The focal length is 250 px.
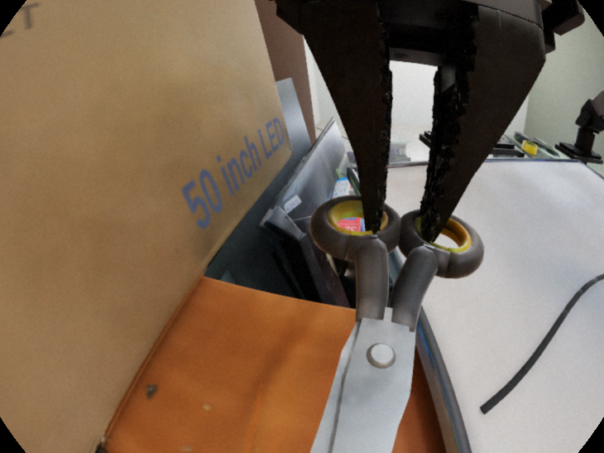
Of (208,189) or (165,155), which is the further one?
(208,189)

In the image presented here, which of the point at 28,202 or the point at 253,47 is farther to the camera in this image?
the point at 253,47

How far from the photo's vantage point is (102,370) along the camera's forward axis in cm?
10.6

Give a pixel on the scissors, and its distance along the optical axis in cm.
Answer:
[374,384], 3.8 cm

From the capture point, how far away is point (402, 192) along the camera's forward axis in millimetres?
243

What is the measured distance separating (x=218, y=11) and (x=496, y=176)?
1.358ft

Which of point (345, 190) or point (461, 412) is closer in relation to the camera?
point (461, 412)

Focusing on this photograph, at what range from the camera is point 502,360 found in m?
0.09

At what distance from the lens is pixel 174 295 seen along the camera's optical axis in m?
0.18

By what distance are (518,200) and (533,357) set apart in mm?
197

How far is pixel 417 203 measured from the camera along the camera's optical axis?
225mm

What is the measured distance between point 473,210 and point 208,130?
0.28 meters

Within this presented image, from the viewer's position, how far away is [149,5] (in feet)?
0.40

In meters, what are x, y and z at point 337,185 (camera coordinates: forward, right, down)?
(1.100, 0.160, -0.188)

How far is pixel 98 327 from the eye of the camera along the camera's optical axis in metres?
0.11

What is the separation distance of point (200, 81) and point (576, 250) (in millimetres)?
415

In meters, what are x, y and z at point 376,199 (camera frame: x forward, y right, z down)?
(0.076, 0.024, -0.008)

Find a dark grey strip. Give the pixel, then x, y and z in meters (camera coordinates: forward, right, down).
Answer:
(539,349), at (0.086, 0.146, 0.075)

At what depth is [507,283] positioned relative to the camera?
132mm
